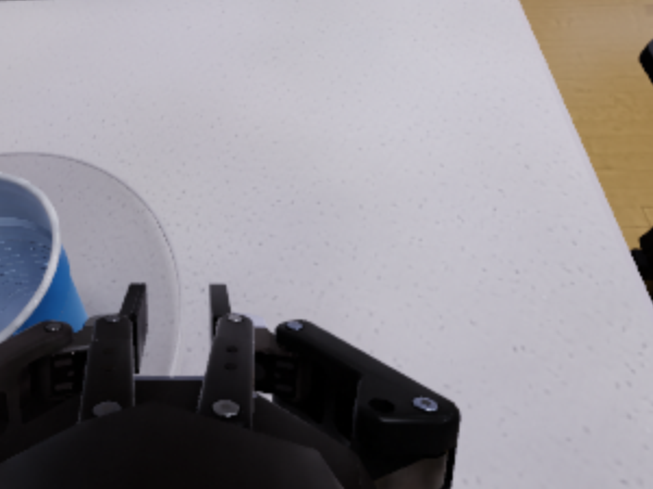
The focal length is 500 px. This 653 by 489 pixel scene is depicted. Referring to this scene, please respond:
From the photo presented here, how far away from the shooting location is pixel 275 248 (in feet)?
1.07

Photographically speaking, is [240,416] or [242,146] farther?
[242,146]

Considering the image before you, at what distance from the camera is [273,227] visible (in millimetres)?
334

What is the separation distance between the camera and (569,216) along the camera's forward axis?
1.193 ft

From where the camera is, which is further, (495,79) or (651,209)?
(651,209)

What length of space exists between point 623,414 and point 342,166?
0.20 metres

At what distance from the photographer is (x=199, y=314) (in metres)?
0.30

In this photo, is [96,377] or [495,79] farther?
[495,79]

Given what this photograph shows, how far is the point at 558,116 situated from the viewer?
1.341 feet

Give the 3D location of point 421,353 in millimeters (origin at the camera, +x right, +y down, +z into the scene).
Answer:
(47, 60, 304)

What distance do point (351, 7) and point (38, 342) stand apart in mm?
423

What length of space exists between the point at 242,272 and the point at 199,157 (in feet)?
0.33

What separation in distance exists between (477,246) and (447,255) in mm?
20

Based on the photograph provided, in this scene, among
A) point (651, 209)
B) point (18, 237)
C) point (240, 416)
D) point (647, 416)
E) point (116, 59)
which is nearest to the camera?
point (240, 416)

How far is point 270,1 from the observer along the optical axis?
458mm

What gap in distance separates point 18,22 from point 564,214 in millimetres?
487

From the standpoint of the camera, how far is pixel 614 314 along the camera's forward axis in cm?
33.2

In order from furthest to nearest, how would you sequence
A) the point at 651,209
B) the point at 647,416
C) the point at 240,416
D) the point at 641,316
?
the point at 651,209
the point at 641,316
the point at 647,416
the point at 240,416

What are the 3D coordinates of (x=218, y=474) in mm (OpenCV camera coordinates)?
(-14, 29, 62)

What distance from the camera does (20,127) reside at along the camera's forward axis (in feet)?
1.16

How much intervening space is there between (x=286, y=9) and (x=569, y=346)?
344 millimetres

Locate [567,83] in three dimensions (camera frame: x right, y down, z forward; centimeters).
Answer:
(67.9, -49.1, 172.4)

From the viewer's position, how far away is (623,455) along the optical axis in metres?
0.29
